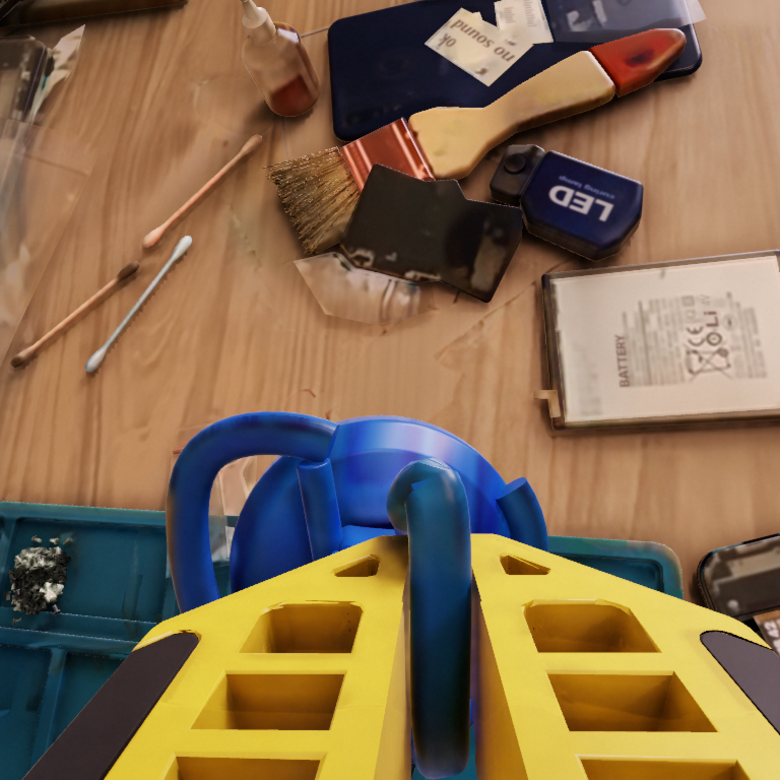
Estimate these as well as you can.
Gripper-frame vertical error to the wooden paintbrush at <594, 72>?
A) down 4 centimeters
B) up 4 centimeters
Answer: B) up 4 centimeters
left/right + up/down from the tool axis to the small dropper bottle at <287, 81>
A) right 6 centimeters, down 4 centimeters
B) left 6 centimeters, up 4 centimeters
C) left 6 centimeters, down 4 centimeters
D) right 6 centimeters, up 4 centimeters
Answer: B) left 6 centimeters, up 4 centimeters
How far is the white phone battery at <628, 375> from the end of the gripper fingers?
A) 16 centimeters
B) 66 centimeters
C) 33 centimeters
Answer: A) 16 centimeters
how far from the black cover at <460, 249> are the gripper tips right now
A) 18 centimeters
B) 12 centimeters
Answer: A) 18 centimeters
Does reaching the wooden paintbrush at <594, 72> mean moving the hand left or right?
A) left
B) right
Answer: B) right
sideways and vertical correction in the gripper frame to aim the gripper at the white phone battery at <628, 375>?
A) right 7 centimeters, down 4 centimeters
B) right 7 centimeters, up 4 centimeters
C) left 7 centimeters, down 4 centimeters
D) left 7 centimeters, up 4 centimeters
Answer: A) right 7 centimeters, down 4 centimeters
